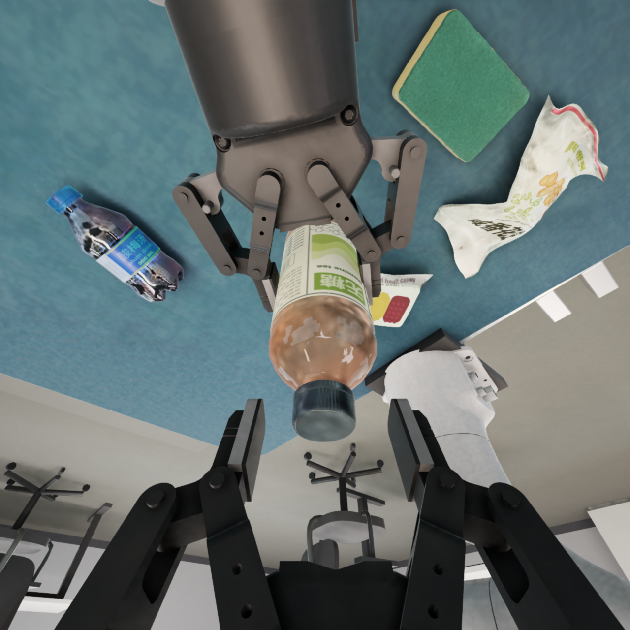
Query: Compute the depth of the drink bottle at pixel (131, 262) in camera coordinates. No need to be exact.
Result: 0.34 metres
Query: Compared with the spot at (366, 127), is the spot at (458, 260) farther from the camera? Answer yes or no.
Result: yes
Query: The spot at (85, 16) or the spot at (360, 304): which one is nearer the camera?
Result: the spot at (360, 304)
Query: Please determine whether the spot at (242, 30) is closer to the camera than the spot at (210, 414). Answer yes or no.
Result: yes
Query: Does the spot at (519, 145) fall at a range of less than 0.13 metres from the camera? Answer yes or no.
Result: no
